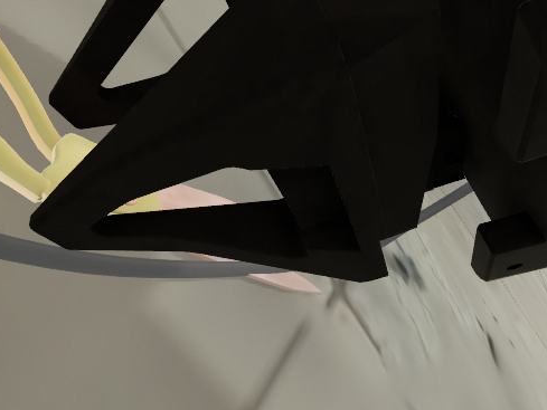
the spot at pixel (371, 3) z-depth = 0.045 m
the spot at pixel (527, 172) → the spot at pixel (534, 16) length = 0.038 m
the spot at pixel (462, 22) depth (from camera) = 0.075 m
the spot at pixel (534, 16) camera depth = 0.040 m
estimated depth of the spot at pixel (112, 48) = 0.103 m
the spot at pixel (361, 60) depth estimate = 0.045 m
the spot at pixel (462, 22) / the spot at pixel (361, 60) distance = 0.039 m
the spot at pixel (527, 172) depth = 0.072 m
